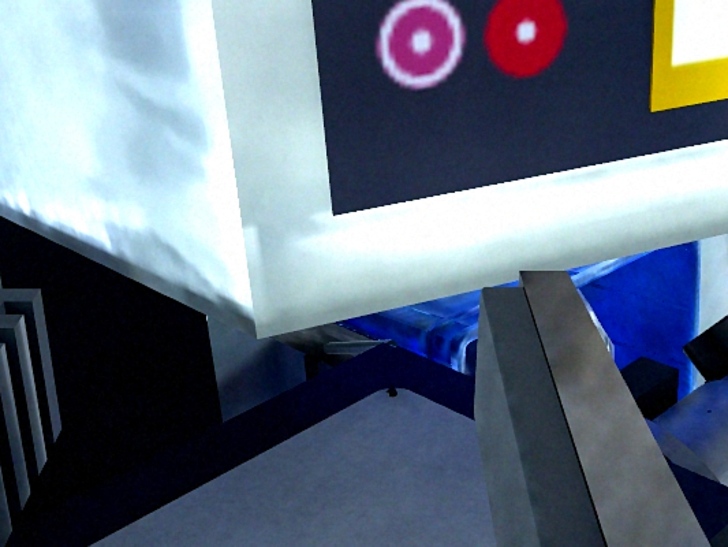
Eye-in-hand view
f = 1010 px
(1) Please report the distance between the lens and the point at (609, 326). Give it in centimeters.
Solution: 184.0 centimetres.
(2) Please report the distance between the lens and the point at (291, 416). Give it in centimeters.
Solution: 51.9 centimetres.
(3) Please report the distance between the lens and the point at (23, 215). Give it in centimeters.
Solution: 22.0 centimetres.
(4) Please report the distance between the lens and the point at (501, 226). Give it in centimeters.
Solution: 17.0 centimetres.
